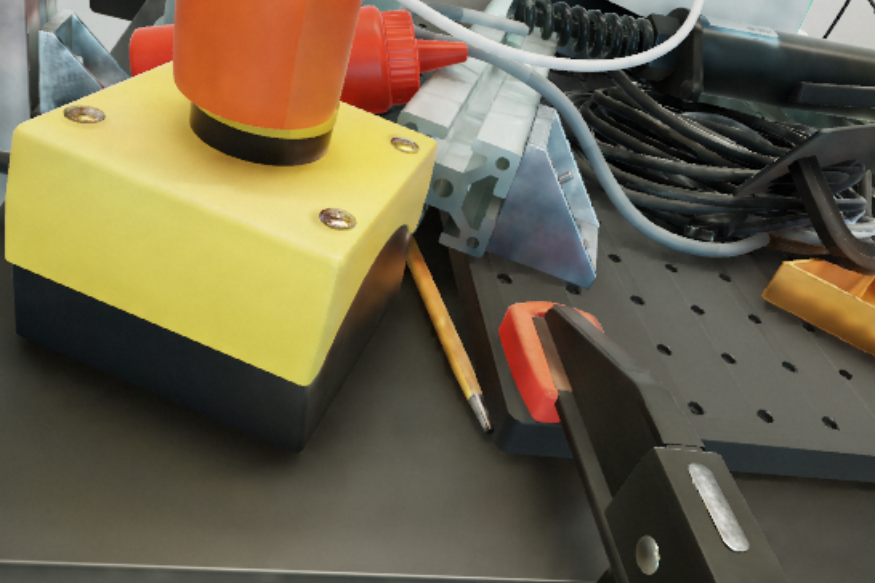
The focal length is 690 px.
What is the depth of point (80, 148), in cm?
13.8
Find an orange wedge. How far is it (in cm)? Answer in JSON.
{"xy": [821, 295], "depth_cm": 26.0}
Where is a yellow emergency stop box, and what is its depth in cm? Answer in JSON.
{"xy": [135, 192], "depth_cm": 13.8}
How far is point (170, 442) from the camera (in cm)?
15.9
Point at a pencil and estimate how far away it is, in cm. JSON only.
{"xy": [419, 266], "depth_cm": 23.3}
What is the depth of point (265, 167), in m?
0.152
